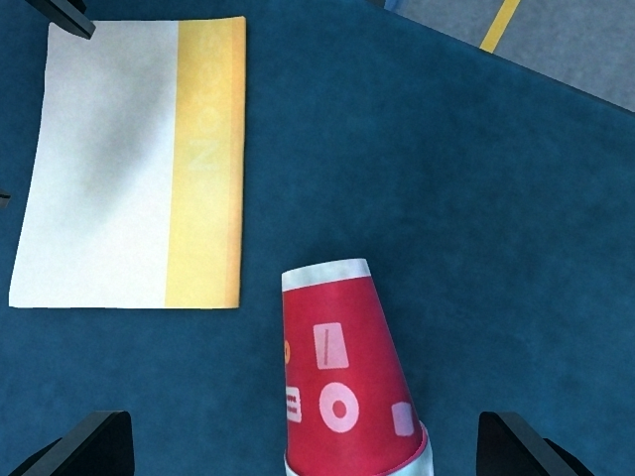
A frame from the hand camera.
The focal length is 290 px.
Please compare the point at (198, 100) and the paper cup located at (351, 386) and say which is nearer to the camera.
(A) the point at (198, 100)
(B) the paper cup located at (351, 386)
B
Find the distance between the point at (209, 121) and the camera.
(A) 375 mm
(B) 207 mm
B
Depth reading at the point at (30, 271)?
(A) 193 mm
(B) 137 mm
(C) 97 mm
(D) 69 mm
A
Let me know the depth of the point at (383, 389).
(A) 138 mm
(B) 360 mm
(C) 223 mm
(D) 85 mm
A
How far back from the lens is the point at (121, 104)?
(A) 102 mm
(B) 209 mm
(C) 879 mm
(D) 429 mm
B
Can you estimate how far the paper cup located at (351, 386) is from the point at (98, 64)?
(A) 548 mm
(B) 388 mm
(C) 274 mm
C
What's the depth of the point at (87, 33) in this frame?
(A) 287 mm
(B) 139 mm
B
What is the depth value of the point at (98, 64)?
(A) 60 mm
(B) 32 mm
(C) 211 mm
(D) 113 mm
C
